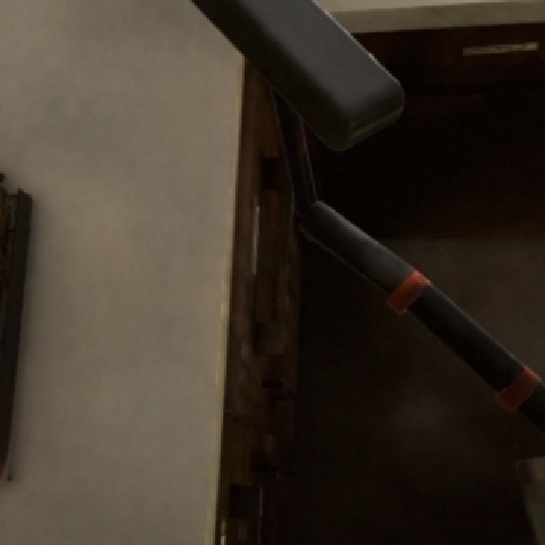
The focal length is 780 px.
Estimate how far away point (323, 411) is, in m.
1.545
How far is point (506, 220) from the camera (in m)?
1.298
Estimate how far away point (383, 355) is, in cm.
153.5
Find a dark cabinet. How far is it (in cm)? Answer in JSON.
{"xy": [250, 264], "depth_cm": 80.0}
